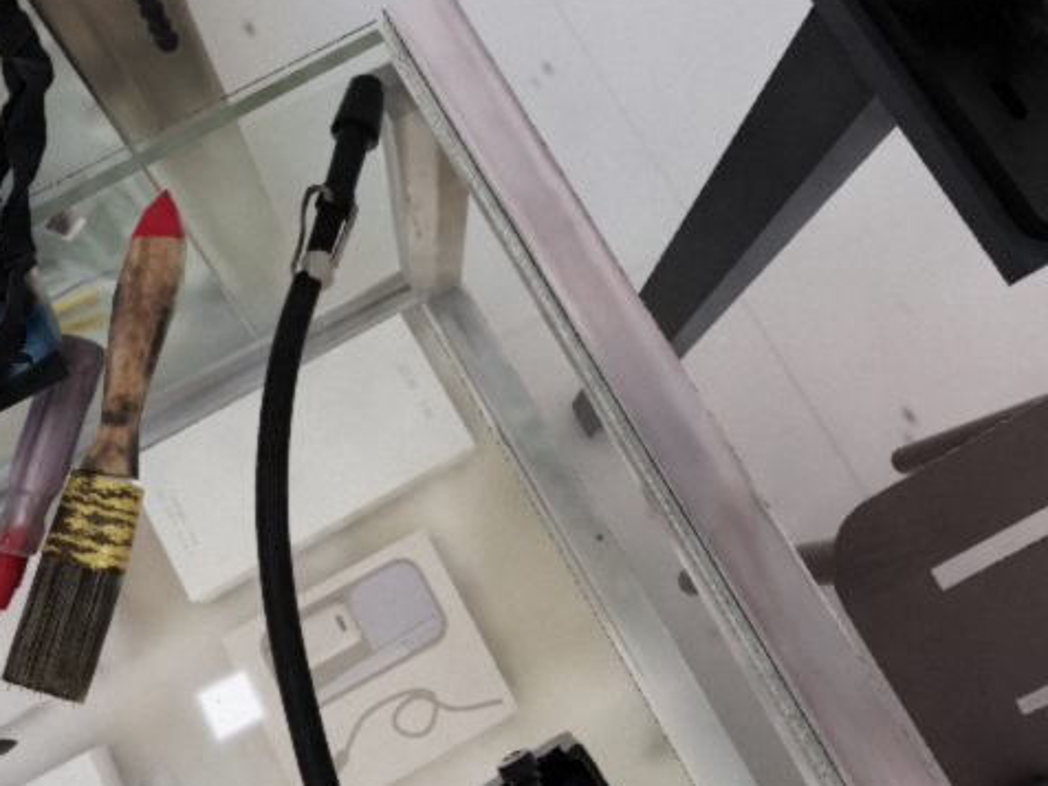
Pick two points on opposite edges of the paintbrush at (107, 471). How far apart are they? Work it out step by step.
Real size ~ 14.8 cm
Edges: (43, 693), (182, 218)
Size in pixels = sqrt((182 - 43)**2 + (693 - 218)**2) = 495 px
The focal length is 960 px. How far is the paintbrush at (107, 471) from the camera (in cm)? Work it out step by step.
Distance from the camera = focal length * real size / size in pixels = 960 * 14.8 / 495 = 28.7 cm
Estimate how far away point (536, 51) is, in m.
1.148
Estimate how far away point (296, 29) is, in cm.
115.2
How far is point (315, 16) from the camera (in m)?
1.156
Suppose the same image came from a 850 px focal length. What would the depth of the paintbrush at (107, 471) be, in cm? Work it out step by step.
Distance from the camera = focal length * real size / size in pixels = 850 * 14.8 / 495 = 25.4 cm
